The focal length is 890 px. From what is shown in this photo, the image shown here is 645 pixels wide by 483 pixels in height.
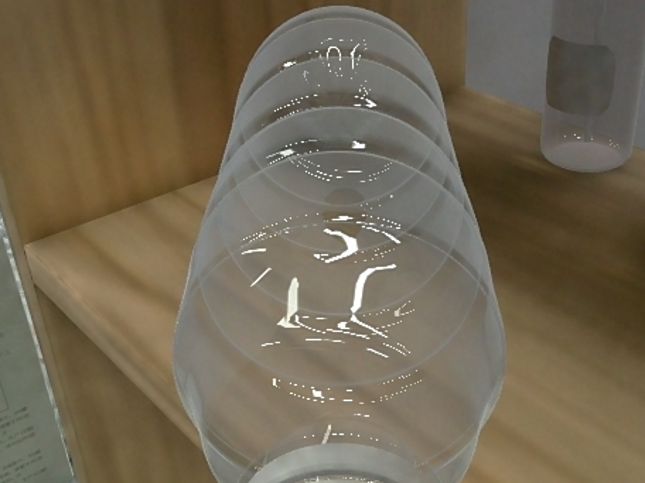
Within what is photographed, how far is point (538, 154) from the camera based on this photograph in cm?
32.2

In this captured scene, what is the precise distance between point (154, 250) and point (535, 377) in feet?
0.413

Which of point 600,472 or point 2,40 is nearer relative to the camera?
point 600,472

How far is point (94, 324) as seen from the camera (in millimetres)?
254

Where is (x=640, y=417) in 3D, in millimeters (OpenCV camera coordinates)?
(73, 40, 200)

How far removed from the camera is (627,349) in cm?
22.2

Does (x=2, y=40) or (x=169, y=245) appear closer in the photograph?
(x=2, y=40)

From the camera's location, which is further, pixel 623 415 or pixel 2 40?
pixel 2 40

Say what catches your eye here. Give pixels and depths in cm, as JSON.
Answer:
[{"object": "clear bottle", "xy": [597, 58], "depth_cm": 28.4}]

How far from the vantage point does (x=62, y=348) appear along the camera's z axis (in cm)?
30.9

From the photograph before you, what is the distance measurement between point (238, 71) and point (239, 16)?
0.061ft

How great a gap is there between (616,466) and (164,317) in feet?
0.410

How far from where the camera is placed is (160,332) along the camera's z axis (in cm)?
24.0

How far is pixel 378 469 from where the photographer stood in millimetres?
124

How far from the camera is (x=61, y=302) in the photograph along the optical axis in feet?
0.900

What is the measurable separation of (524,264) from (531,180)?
56 millimetres

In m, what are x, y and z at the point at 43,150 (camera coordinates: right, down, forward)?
(-0.086, -0.028, 0.278)

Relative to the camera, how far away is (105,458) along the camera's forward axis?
33.9 centimetres
